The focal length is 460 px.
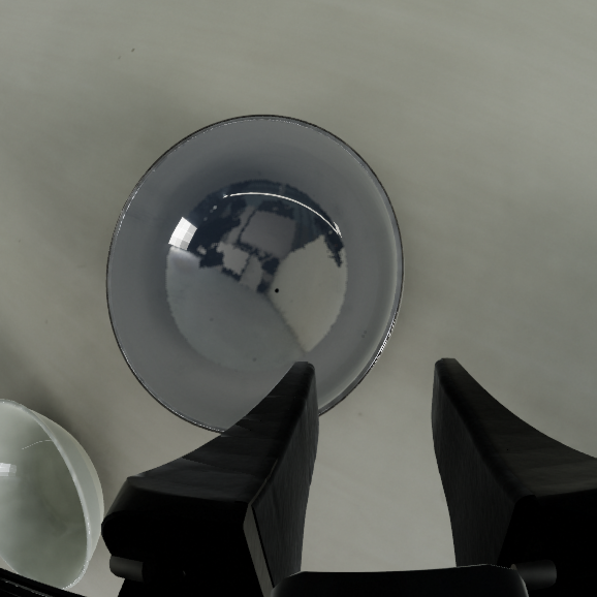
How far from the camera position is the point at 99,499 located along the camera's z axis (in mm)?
261

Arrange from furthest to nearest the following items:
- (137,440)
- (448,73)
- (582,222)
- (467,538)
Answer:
(137,440), (448,73), (582,222), (467,538)

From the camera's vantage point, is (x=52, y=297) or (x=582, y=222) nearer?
(x=582, y=222)

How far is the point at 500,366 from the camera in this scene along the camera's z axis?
226 mm

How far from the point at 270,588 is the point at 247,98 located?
0.279 meters

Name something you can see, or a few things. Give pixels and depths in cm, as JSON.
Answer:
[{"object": "grey bowl", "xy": [293, 270], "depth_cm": 25.0}, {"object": "white bowl", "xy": [52, 522], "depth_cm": 29.4}]

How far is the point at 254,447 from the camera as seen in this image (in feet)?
0.263

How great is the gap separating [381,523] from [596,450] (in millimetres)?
127

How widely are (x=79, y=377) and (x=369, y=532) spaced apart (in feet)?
0.715

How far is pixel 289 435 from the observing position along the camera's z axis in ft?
0.285

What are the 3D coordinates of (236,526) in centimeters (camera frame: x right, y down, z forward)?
(-0.9, 2.9, 5.4)

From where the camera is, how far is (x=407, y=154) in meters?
0.249

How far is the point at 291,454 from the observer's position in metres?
0.087

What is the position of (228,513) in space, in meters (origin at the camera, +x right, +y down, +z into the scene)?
(-0.010, 0.028, 0.055)

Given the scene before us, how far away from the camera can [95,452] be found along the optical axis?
0.968 ft

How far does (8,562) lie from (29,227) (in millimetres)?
253

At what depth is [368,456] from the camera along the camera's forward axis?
0.243m
